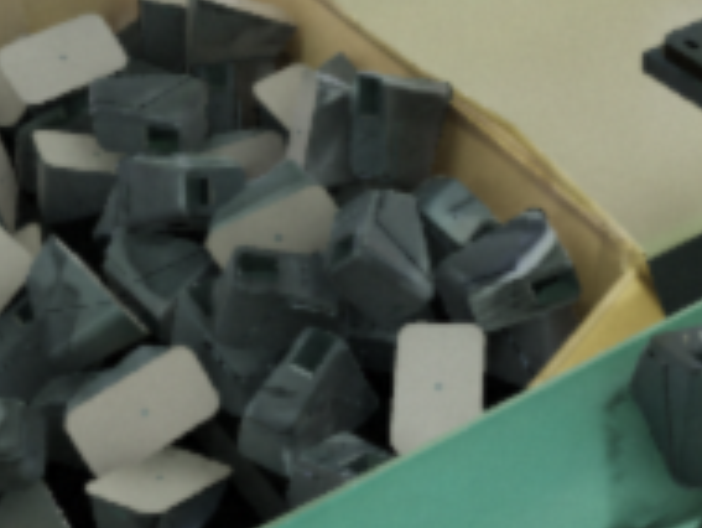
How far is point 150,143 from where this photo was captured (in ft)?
2.969

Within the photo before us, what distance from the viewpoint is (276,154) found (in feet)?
3.023

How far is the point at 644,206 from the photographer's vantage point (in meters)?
1.917

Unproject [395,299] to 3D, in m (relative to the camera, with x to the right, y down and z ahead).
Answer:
(0.022, 0.017, 0.762)

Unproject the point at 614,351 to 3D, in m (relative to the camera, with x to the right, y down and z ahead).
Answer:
(0.107, 0.036, 0.624)

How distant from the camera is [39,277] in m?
0.827

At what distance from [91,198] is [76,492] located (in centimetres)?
18.9

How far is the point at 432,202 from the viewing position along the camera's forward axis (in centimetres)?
79.7

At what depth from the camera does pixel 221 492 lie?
0.776 metres

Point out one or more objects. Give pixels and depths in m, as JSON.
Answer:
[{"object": "dock", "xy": [689, 425], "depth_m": 0.550}]

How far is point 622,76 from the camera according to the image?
2170 mm

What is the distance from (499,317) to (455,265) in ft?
0.111

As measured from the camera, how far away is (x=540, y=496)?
1.847 feet
